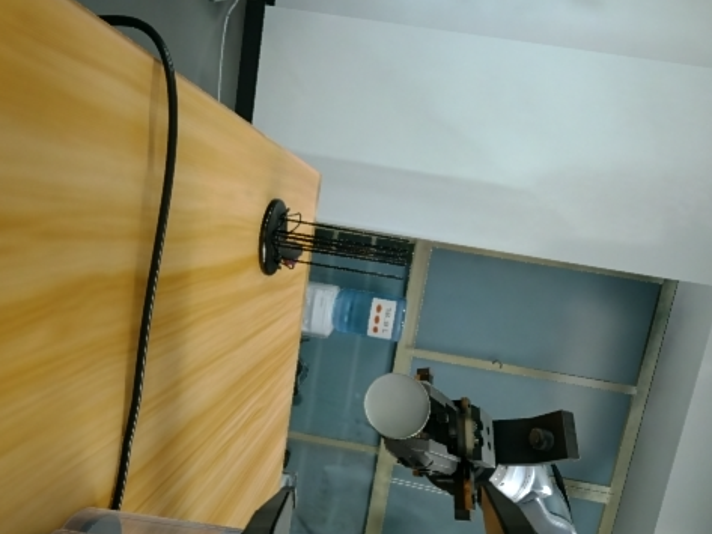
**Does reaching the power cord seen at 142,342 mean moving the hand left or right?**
left

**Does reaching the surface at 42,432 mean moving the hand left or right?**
left

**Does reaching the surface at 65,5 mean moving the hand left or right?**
left

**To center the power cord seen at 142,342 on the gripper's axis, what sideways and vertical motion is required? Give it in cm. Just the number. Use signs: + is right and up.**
[-18.1, -5.0]

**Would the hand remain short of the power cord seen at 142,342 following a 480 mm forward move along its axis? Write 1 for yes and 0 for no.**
0

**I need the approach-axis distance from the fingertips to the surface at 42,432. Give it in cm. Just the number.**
12.1

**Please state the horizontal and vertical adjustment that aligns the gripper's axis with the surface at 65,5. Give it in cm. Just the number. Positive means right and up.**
[-16.4, 16.1]

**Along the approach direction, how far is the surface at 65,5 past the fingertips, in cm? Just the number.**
16.9

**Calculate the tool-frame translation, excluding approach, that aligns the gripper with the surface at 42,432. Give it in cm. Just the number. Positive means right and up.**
[-20.2, -6.8]

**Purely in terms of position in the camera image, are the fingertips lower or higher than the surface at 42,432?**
lower

